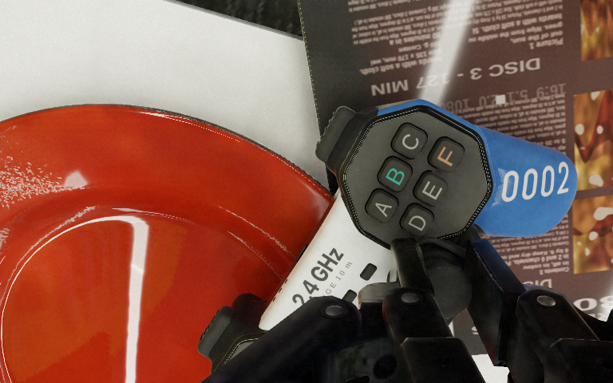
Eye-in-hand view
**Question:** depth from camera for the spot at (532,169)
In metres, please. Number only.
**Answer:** 0.168

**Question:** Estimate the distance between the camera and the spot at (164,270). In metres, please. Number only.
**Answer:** 0.231

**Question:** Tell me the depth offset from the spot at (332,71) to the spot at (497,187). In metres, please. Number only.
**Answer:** -0.025

